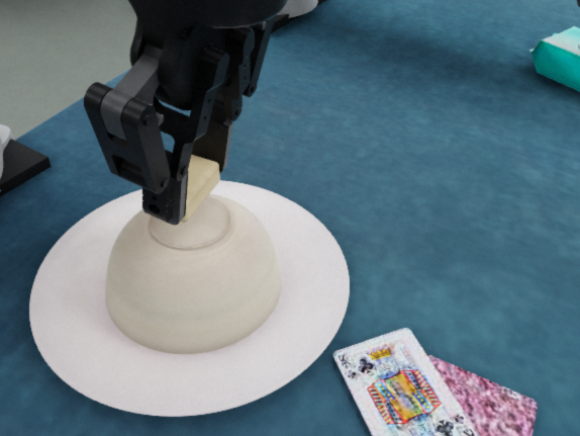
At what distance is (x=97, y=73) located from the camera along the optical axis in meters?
2.073

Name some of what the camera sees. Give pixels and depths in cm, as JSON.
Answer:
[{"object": "face-down playing card", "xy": [508, 419], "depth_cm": 33.2}, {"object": "white plate", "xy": [66, 346], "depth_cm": 34.7}, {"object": "upturned bowl", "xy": [216, 275], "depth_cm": 33.6}]

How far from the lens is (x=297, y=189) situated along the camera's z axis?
48.6cm

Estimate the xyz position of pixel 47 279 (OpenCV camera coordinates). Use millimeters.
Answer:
(-156, 40, 383)

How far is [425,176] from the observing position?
0.507m

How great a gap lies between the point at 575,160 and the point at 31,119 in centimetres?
170.9

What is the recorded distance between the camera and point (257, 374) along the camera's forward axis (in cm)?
33.7

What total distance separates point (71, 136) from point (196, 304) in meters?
0.274

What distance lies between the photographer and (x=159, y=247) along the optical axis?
0.340 metres

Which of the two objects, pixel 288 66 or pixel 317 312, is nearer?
pixel 317 312

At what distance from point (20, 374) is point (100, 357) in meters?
0.048

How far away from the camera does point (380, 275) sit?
0.416 meters

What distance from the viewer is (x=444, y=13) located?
2.608 ft

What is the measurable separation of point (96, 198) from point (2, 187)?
7.2cm

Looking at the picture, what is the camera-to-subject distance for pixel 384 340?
0.369 metres

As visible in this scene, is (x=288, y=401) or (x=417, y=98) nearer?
(x=288, y=401)

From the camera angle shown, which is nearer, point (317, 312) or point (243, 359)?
point (243, 359)

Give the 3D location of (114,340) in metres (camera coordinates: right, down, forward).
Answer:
(-0.106, 0.074, 0.356)
